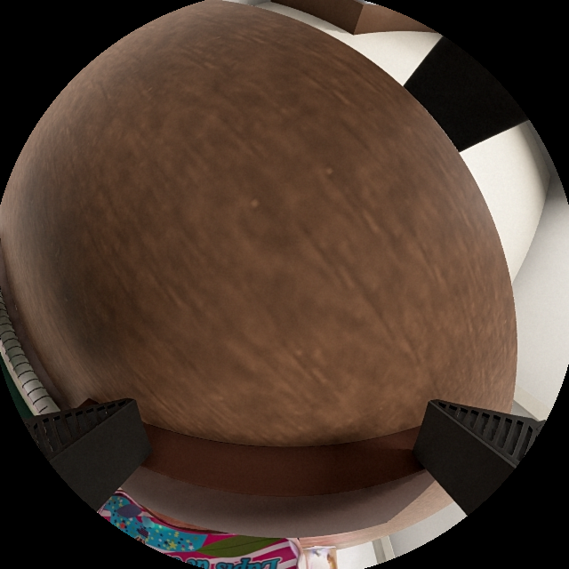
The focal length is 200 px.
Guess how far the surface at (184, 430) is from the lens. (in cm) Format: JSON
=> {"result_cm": 6.7}
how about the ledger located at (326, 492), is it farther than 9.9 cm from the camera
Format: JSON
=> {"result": false}
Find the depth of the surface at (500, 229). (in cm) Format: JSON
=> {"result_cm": 74.7}
